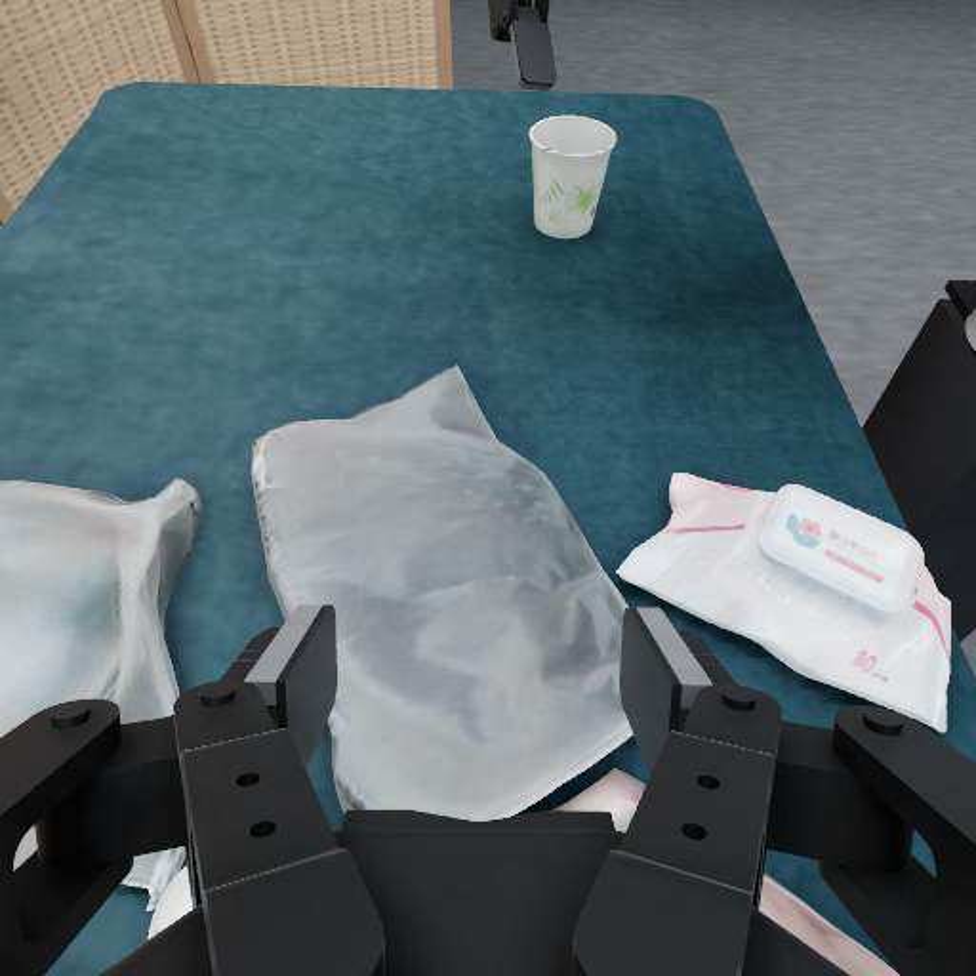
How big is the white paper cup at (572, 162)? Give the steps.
Real span ≈ 10.1 cm
Endpoints: (572, 116), (572, 238)
Apparent span = 238 - 116 = 122 px
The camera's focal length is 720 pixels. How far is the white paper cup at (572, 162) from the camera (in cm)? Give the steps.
Distance = focal length × real span / apparent span = 720 × 10.1 / 122 = 59.6 cm
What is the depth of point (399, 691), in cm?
33.7
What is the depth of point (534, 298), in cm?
59.4
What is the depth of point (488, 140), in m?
0.77
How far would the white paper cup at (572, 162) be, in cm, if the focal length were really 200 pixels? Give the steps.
Distance = focal length × real span / apparent span = 200 × 10.1 / 122 = 16.6 cm
